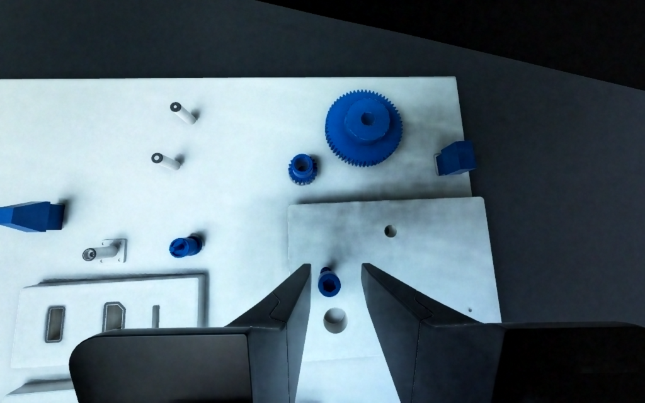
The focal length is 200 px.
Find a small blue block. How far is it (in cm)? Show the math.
Location: (51, 218)
Endpoints: (32, 201), (32, 232)
Apparent size = 232 - 201 = 31 px
Physical size ≈ 2.1 cm
Depth = focal length × physical size / apparent size = 200 × 2.1 / 31 = 13.5 cm
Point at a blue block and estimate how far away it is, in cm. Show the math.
Location: (465, 157)
Endpoints: (452, 143), (458, 174)
Apparent size = √((458 - 452)² + (174 - 143)²) = 32 px
Physical size ≈ 2.4 cm
Depth = focal length × physical size / apparent size = 200 × 2.4 / 32 = 15.0 cm
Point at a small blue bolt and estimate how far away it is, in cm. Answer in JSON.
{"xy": [326, 276], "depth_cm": 10.9}
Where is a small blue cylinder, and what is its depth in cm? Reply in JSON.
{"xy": [179, 250], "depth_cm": 13.2}
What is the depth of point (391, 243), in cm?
14.2
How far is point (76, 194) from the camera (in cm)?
14.9
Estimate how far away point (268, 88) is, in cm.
16.7
